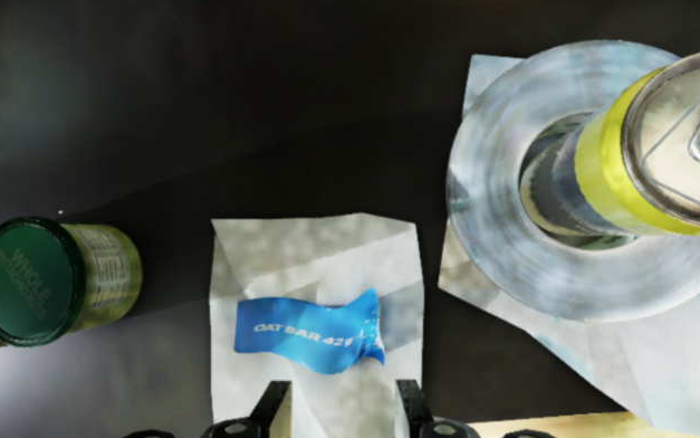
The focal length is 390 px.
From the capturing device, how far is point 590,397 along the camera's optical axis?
0.252 metres

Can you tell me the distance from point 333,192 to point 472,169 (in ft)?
0.352

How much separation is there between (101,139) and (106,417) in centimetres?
23.3

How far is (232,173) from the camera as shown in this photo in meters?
0.311

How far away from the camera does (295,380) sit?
0.910 ft

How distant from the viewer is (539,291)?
216 mm

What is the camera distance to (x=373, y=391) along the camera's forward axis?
271 mm

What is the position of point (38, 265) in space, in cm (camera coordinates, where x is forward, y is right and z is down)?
(26.7, -21.1, 3.1)

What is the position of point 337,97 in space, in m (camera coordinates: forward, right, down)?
(0.295, -0.009, -0.091)

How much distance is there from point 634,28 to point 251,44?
0.885ft

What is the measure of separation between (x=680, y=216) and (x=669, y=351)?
0.172 m

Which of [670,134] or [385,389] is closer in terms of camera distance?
[670,134]

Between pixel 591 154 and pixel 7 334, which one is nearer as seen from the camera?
pixel 591 154

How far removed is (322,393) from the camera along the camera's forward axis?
0.266 metres

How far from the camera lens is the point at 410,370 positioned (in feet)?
0.887

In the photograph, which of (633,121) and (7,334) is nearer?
(633,121)

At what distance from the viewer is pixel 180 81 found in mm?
324
